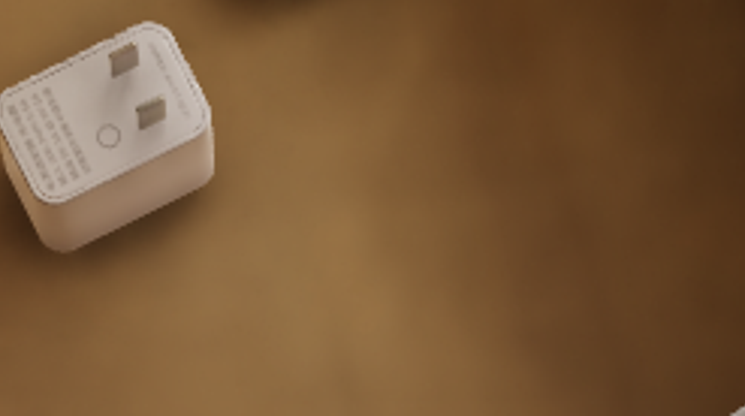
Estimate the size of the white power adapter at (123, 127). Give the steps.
Physical size ≈ 4.5 cm
Edges: (12, 183), (198, 90)
Apparent size = √((198 − 12)² + (183 − 90)²) = 208 px
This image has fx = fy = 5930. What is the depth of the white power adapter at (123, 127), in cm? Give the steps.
Depth = focal length × physical size ÷ apparent size = 5930 × 4.5 ÷ 208 = 128.3 cm
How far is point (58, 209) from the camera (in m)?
1.209
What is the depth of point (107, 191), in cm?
121.4
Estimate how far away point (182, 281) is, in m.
1.247
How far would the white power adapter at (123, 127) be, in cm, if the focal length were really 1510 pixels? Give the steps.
Depth = focal length × physical size ÷ apparent size = 1510 × 4.5 ÷ 208 = 32.7 cm
